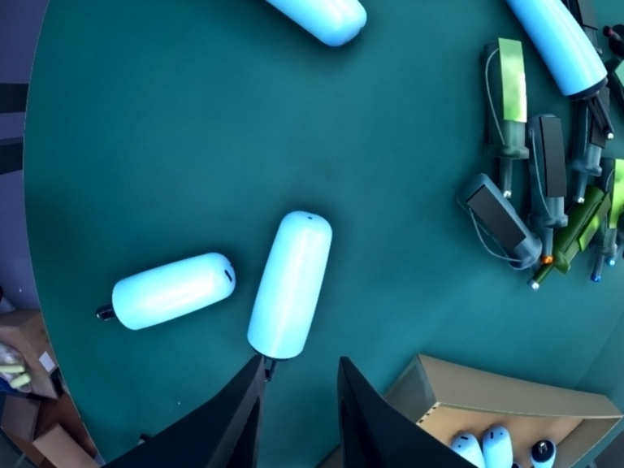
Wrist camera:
[INFO] lens-to-blue-grey cylinder @ (478, 206) distance: 16.1 cm
[INFO] true distance the spot at pixel (575, 34) to the blue-grey cylinder @ (478, 206): 13.4 cm
[INFO] depth separation the spot at pixel (575, 34) to the spot at pixel (127, 283): 8.1 cm
[INFO] camera range to the spot at pixel (19, 89): 26.5 cm
[INFO] the spot at pixel (19, 89) to the spot at pixel (525, 10) straight line: 60.0 cm
[INFO] lens-to-spot at pixel (48, 48) distance: 15.3 cm
[INFO] depth at the spot at pixel (525, 10): 11.9 cm
[INFO] real distance the spot at pixel (127, 283) to the spot at pixel (48, 48): 21.8 cm
